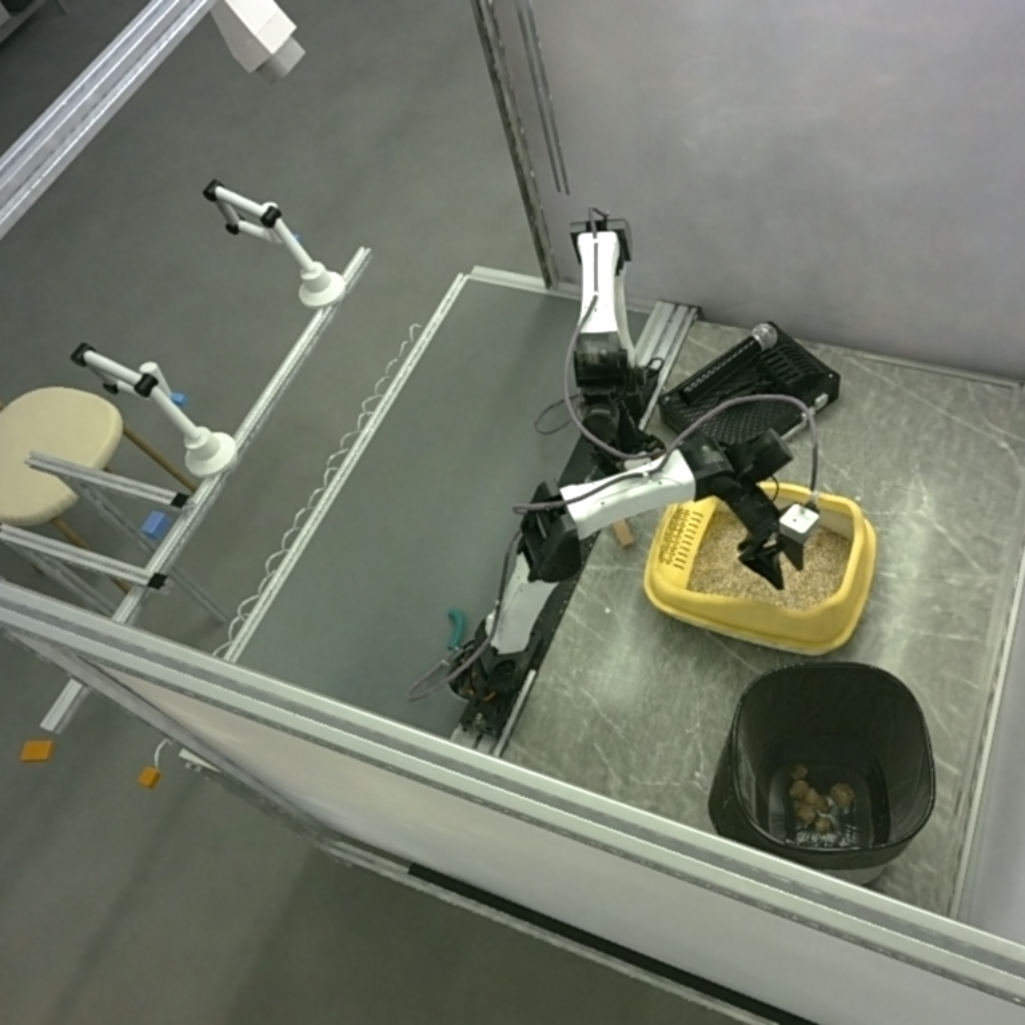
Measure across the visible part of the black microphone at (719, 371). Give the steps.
Real size ≈ 22.9 cm
Edge pixels: (683, 401), (773, 329)
Apparent size = √((773 - 683)² + (401 - 329)²) = 115 px
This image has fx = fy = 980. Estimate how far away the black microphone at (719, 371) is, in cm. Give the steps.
Depth = focal length · real size / apparent size = 980 · 22.9 / 115 = 195.1 cm
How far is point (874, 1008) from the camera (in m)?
1.070
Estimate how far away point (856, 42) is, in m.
1.469
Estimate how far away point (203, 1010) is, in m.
2.198
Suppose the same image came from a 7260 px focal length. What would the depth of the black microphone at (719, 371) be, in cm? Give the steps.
Depth = focal length · real size / apparent size = 7260 · 22.9 / 115 = 1445.7 cm
